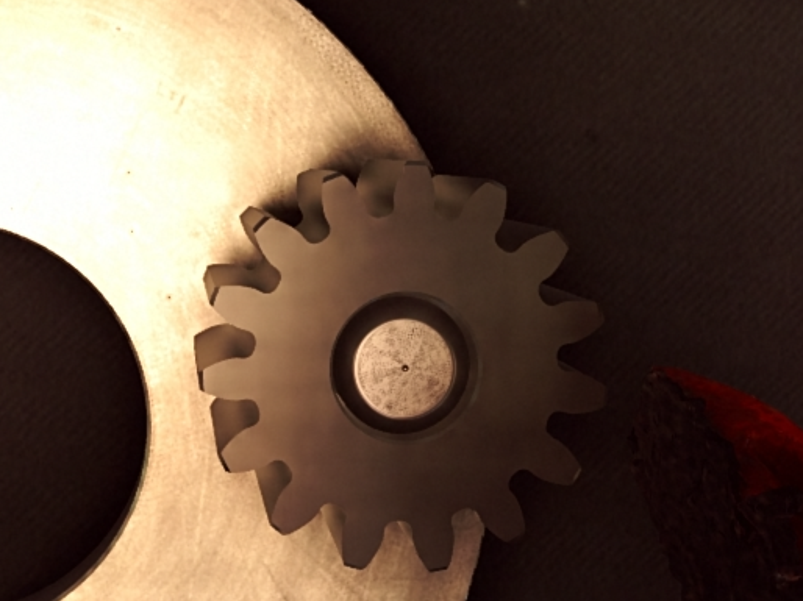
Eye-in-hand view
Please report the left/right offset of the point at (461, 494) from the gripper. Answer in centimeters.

2.2 cm right.

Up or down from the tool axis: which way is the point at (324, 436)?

Down.

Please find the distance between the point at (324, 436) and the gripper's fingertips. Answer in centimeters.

2.3 cm.

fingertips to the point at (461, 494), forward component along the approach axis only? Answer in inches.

0.6 in.

